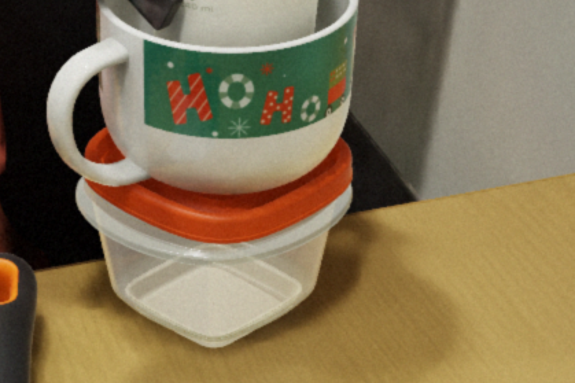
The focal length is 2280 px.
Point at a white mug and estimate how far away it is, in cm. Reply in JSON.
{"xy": [155, 109], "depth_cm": 101.7}
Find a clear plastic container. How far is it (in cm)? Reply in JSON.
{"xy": [183, 269], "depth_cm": 105.7}
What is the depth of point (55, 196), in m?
1.414
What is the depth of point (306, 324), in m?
1.114
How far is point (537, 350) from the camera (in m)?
1.094
